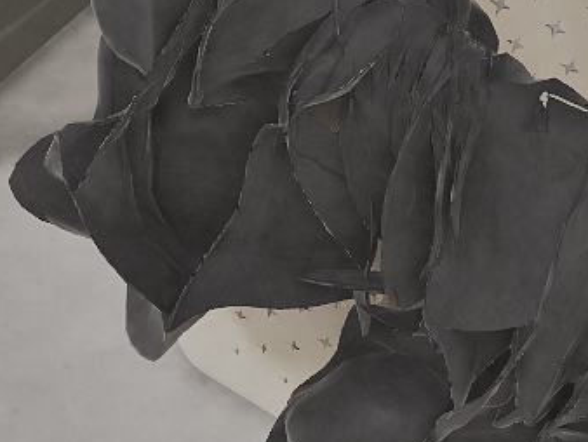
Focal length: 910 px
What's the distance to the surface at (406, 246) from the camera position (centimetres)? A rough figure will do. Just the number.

33

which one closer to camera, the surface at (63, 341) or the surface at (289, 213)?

surface at (289, 213)

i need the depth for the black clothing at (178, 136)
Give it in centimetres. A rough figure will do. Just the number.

35

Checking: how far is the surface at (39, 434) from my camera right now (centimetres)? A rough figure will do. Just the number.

55

